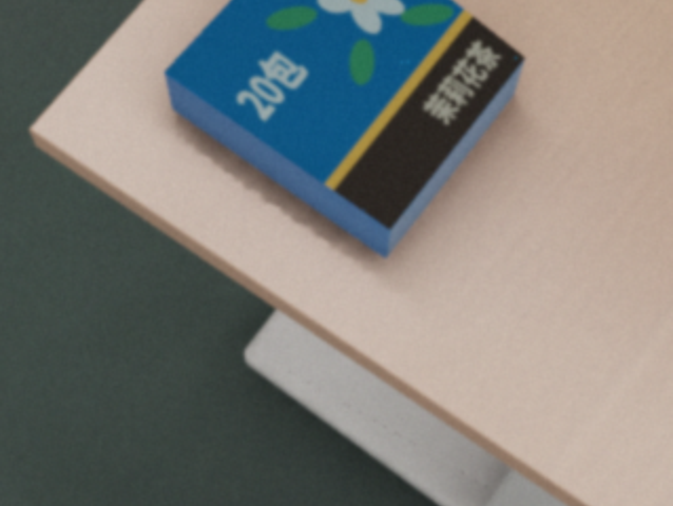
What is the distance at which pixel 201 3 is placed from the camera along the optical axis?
3.071ft

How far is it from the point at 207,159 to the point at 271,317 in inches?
26.78

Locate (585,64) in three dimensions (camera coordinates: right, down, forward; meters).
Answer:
(0.133, -0.101, 0.929)

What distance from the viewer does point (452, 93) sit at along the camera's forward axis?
0.868 meters

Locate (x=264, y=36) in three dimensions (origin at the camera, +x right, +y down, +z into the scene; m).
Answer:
(-0.036, -0.109, 0.875)

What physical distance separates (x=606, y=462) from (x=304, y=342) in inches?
28.53

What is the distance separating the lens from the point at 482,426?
87.1cm

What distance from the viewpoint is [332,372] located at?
1564 millimetres

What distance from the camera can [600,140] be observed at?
917 millimetres

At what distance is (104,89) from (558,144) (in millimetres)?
243

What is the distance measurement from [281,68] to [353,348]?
147 millimetres

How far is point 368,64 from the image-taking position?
872 millimetres

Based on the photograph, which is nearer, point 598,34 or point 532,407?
point 532,407

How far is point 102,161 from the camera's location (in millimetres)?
909

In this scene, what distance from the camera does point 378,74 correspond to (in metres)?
0.870

